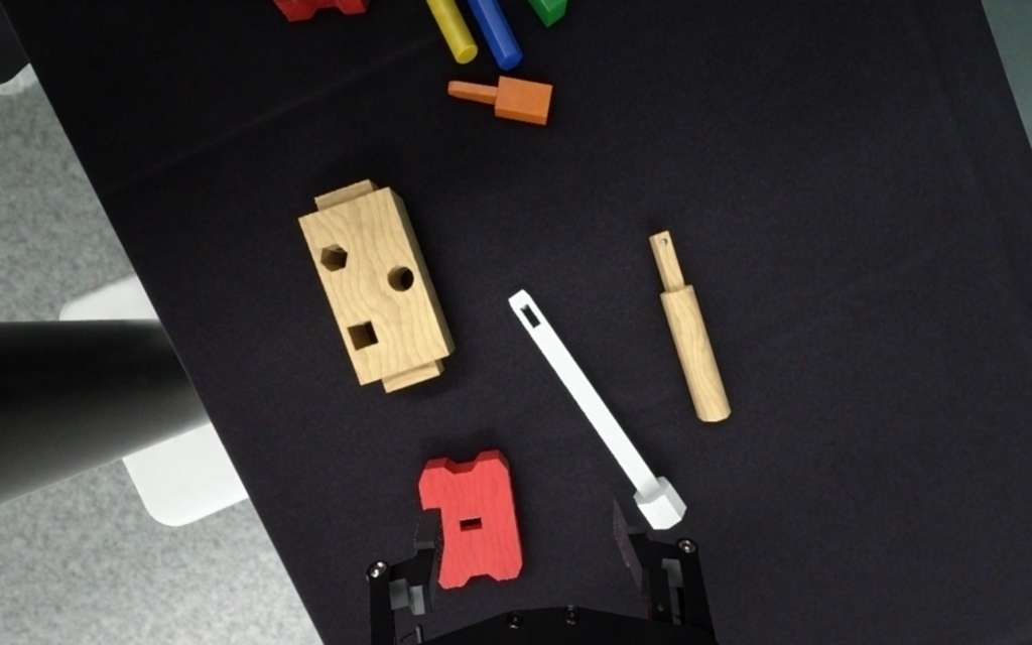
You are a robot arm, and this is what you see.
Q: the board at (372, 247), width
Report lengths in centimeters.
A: Roughly 6.2 centimeters
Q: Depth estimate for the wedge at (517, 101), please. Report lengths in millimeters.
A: Roughly 256 millimeters
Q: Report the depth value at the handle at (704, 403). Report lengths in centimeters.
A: Roughly 26.5 centimeters
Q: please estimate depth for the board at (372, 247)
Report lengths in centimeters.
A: Roughly 24.3 centimeters
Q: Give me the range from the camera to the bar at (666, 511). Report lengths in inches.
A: Roughly 10.2 inches
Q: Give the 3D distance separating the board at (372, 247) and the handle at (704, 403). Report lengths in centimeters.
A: Roughly 23.6 centimeters
